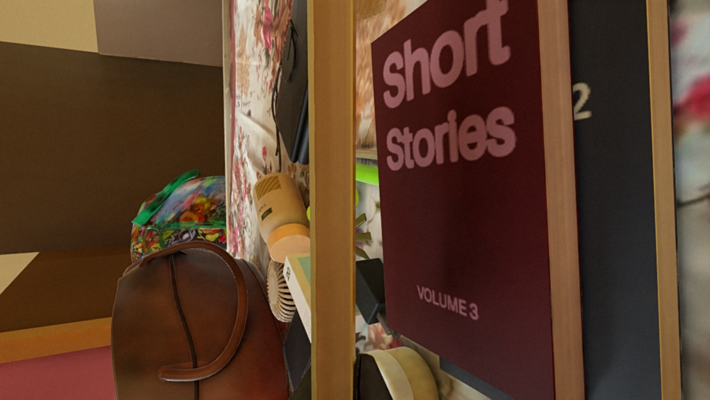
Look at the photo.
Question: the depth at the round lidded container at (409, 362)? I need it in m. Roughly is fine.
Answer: 0.26

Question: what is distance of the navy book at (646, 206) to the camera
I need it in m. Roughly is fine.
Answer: 0.13

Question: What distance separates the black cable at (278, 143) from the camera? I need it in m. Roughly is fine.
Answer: 0.53

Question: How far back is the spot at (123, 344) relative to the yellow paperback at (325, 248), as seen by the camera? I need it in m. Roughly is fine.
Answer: 0.38

